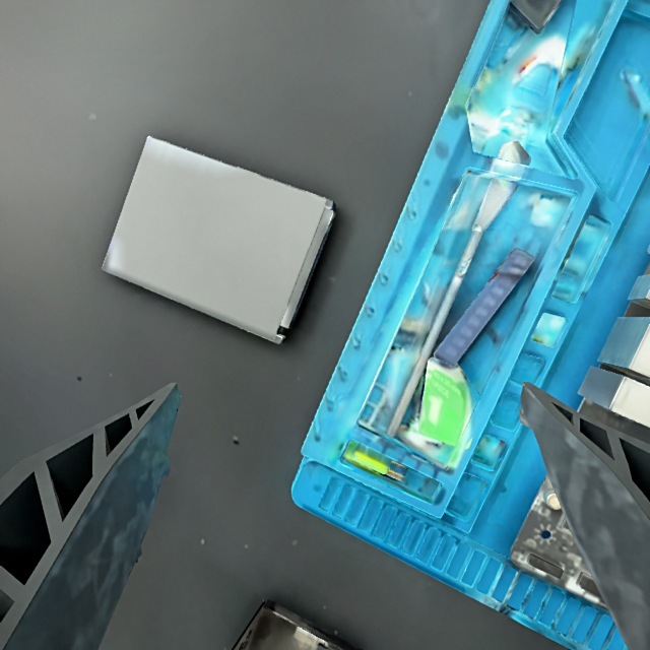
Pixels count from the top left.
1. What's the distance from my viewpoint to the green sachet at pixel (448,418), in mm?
234 millimeters
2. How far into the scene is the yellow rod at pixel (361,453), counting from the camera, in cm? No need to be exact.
24 centimeters
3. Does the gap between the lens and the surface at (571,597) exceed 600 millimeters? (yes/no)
no
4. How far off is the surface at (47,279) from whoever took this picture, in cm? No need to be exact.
28 centimeters
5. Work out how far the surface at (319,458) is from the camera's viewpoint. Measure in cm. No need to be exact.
24 centimeters
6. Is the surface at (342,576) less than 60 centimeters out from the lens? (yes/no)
yes
